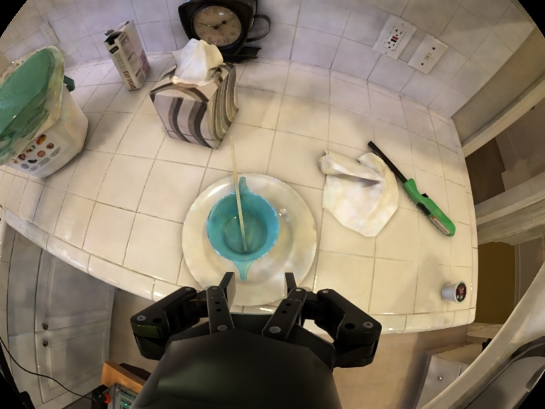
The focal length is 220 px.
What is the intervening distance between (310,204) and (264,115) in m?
0.21

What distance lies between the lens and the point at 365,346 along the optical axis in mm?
90

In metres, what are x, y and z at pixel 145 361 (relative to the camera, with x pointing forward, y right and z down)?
(0.971, -0.793, 0.980)

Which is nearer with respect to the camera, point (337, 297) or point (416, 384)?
point (337, 297)

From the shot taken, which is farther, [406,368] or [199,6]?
[406,368]

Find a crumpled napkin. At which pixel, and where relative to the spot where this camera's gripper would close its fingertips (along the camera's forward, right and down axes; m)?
(358, 189), offset (0.199, 0.173, -0.100)

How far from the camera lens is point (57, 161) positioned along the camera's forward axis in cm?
33.0

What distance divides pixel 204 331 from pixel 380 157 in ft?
1.50

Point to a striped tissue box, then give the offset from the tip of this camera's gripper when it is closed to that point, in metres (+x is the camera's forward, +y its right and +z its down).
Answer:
(184,100), offset (0.089, -0.118, -0.225)

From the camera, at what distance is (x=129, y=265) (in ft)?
1.06

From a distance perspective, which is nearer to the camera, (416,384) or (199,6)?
(199,6)

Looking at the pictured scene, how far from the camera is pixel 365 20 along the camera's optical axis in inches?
13.57

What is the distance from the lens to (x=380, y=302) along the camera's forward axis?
13.44 inches

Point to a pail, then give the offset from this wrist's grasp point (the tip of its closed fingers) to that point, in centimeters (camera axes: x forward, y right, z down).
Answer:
[60,129], offset (8.9, -42.4, -22.5)

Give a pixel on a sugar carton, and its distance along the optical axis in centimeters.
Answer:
[128, 52], 34.4 centimeters

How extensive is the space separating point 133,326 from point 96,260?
342 mm

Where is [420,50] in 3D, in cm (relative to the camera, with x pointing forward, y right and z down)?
(35.9, 36.4, -37.9)

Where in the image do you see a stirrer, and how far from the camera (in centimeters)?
(244, 244), 32.5 centimeters

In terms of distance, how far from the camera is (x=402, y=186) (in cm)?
41.3

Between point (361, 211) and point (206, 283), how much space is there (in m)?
0.29

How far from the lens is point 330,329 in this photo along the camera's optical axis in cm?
12.7

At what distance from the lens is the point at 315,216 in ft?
1.25
